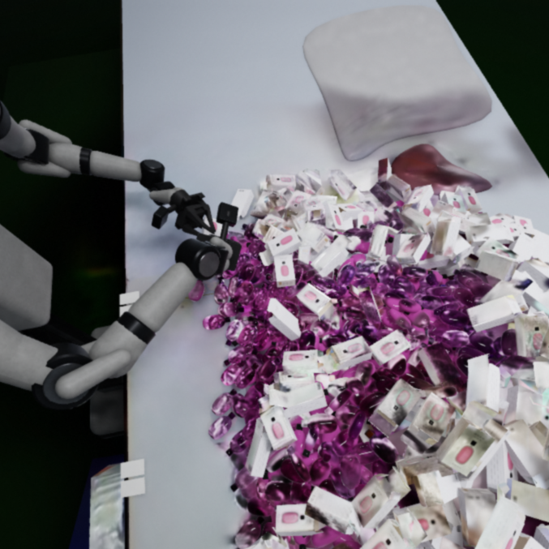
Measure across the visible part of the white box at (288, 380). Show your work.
Actual size ≈ 11.9 cm
Endpoints: (264, 387), (313, 373)
Size in the image = sqrt((313 - 264)^2 + (387 - 373)^2) = 51 px
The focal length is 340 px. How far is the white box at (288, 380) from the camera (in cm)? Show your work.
Distance from the camera = focal length * actual size / size in the image = 340 * 11.9 / 51 = 79.3 cm
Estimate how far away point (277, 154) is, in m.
1.153
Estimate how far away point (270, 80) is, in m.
1.295
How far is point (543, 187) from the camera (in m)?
1.048
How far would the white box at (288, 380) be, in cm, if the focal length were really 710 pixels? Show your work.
Distance from the camera = focal length * actual size / size in the image = 710 * 11.9 / 51 = 165.7 cm
